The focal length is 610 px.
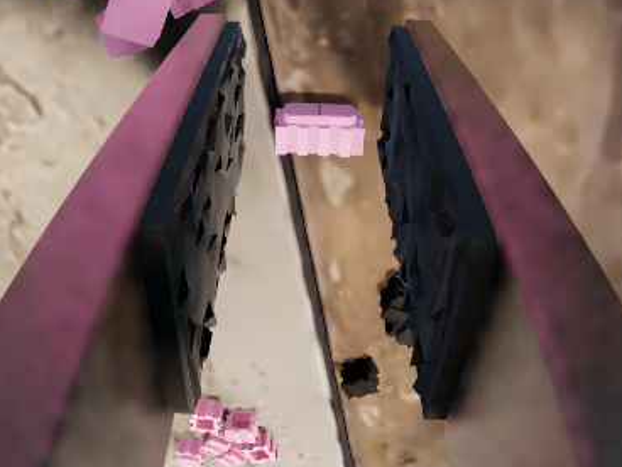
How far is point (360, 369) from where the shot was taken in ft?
0.475

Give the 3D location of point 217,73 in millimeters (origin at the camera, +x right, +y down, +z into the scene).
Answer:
(-10, -18, 66)

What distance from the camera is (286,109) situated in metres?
0.102

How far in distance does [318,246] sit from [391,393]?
5.2 centimetres

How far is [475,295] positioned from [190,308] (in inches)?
0.96

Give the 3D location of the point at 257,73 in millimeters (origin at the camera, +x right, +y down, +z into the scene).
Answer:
(-9, -28, 102)

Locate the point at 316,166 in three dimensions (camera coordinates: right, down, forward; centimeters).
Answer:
(0.1, -1.3, 11.3)

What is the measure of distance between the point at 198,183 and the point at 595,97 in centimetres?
8.4

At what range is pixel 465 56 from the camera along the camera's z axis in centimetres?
10.0

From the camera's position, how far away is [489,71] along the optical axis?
101 millimetres

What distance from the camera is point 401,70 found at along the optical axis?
0.073m

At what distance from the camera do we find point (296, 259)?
0.416 feet

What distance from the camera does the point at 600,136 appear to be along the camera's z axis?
0.355ft

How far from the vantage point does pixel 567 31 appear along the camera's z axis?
96 millimetres

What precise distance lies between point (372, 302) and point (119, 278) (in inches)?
3.93

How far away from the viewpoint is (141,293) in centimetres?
4.4
